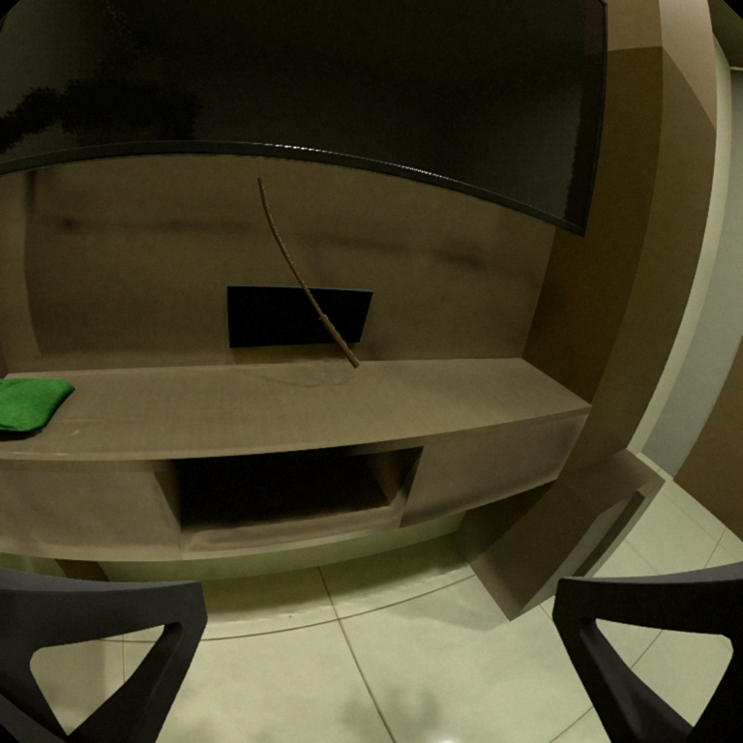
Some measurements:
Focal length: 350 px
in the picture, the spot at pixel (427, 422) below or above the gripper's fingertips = above
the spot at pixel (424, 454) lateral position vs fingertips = right 0.070 m
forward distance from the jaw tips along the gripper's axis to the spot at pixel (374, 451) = 0.359 m
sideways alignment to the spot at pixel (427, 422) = right 0.075 m
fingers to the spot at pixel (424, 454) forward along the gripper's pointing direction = 0.399 m
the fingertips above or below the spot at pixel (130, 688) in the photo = above
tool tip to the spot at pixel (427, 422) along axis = 0.407 m
